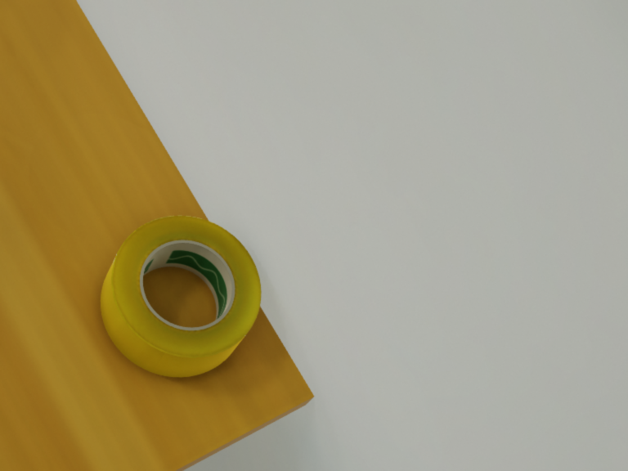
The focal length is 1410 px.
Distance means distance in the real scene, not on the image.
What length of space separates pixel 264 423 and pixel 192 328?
115 mm

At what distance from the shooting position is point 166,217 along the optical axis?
3.958ft

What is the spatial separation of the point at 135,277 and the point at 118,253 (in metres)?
0.025

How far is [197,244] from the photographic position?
3.955 ft

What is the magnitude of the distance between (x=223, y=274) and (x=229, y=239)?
0.031 meters

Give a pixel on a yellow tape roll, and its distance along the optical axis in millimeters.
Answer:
[160, 248], 1193 millimeters

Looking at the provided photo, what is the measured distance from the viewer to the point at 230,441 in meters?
1.202

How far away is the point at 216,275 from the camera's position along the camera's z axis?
1228mm

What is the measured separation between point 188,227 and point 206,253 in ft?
0.088

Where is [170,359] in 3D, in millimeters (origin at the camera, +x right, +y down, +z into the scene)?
(-119, 103, 1167)

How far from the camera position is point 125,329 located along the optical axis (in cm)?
116.4

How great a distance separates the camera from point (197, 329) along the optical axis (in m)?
1.173

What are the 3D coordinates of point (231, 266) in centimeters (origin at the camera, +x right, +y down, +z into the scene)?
(-7.1, 2.6, 120.7)

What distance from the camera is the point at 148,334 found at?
115.7cm

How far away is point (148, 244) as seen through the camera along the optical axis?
1191mm
